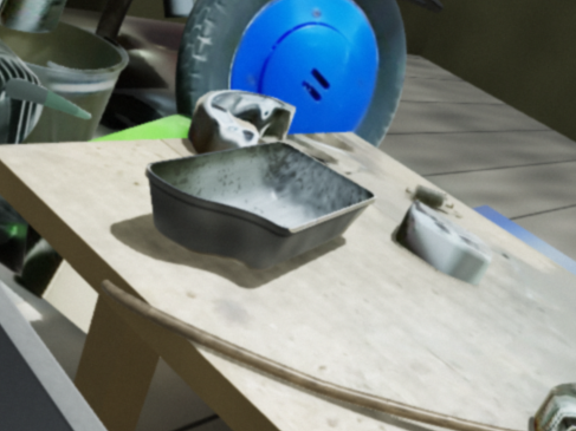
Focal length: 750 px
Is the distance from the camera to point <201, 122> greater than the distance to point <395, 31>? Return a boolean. false
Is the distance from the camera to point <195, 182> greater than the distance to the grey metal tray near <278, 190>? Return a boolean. false
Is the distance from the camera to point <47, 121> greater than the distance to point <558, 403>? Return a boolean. true
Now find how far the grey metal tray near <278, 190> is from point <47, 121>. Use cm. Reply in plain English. My estimate is 42.5 centimeters.
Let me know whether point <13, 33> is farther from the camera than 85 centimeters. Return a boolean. true
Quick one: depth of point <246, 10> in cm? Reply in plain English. 102.3 centimeters, roughly.
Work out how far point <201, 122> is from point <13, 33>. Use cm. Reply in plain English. Roughly 52.3 centimeters in a straight line.
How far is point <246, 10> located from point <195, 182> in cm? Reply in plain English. About 53.2 centimeters apart.
